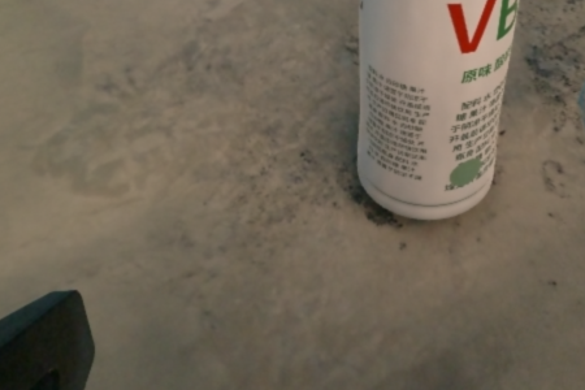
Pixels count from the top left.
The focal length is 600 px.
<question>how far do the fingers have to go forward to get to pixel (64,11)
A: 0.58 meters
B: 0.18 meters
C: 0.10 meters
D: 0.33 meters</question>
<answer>D</answer>
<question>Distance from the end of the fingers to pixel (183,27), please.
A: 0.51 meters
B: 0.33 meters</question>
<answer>B</answer>
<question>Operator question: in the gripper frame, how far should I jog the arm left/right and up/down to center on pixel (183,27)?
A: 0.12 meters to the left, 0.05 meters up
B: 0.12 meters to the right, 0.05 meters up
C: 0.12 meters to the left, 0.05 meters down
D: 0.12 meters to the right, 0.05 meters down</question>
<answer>C</answer>
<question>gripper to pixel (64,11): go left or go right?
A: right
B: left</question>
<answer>B</answer>
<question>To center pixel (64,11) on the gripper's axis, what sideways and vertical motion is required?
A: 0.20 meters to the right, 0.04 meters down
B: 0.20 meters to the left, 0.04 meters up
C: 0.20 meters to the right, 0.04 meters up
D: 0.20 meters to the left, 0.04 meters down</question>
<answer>D</answer>
